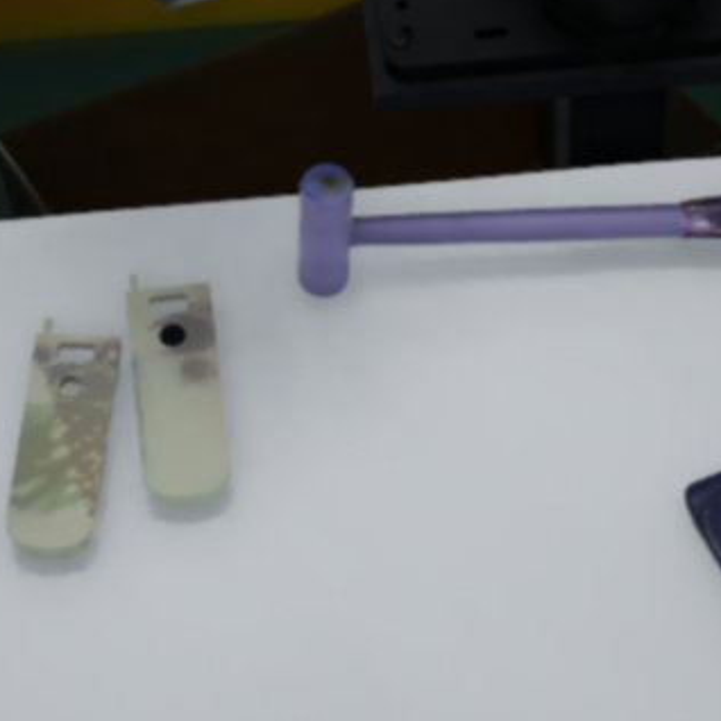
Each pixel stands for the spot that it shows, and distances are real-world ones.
distance from point <490, 132> to point <638, 32> = 0.9 metres
point <490, 137> range from camera = 2.3 metres
point <490, 132> camera range = 2.3 metres
point <638, 32> or point <336, 139> farther away = point <336, 139>
point <434, 232> camera depth = 1.3 metres
distance from camera to point <173, 82> = 2.1 metres
